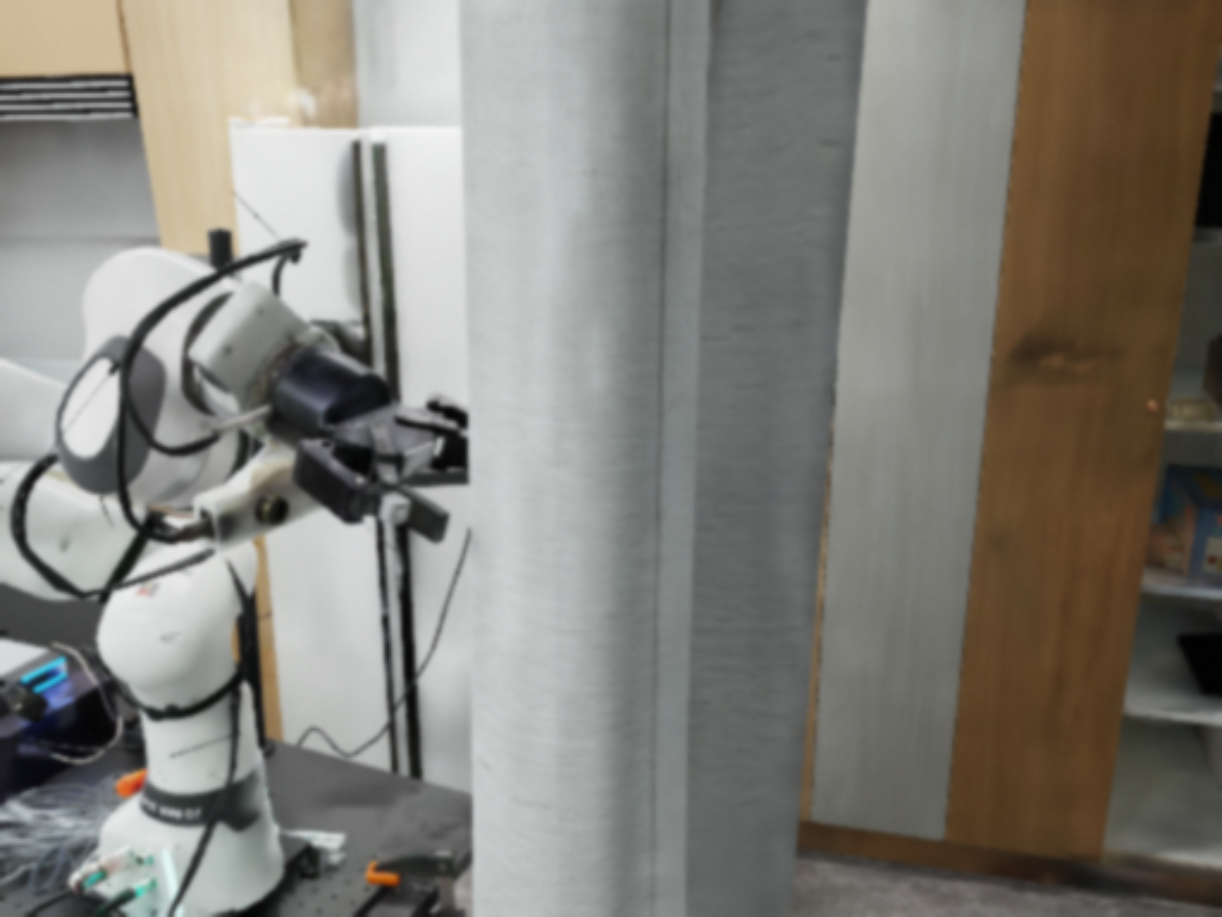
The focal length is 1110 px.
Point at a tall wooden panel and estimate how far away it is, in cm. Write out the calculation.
Pixel: (1051, 462)
Edges: (986, 414), (1164, 432)
Span in pixels = sqrt((1164 - 986)^2 + (432 - 414)^2) = 179 px
Real span ≈ 33.4 cm
Depth = focal length * real span / span in pixels = 1110 * 33.4 / 179 = 207.1 cm
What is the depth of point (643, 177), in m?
0.588
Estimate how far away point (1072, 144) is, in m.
2.061
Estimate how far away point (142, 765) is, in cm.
150.4
